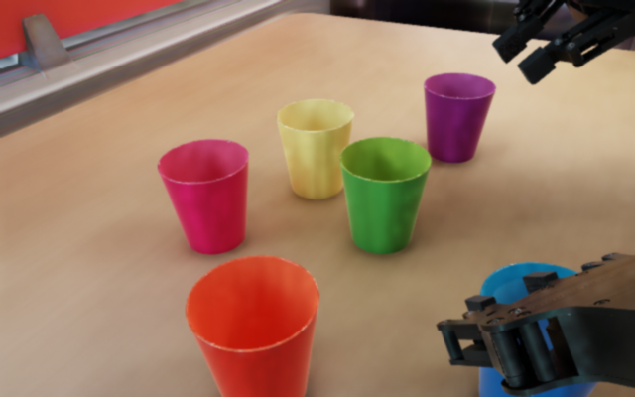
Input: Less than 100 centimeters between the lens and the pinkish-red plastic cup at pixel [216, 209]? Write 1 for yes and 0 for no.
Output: 1
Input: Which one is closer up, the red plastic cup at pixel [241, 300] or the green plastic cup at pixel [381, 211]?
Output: The closer one is the red plastic cup.
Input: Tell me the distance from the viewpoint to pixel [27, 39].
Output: The camera is 70.4 centimeters from pixel [27, 39].
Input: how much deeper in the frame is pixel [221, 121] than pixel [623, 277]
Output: Roughly 50.4 centimeters.
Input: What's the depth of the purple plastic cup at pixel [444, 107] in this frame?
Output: Depth: 52.6 centimeters.
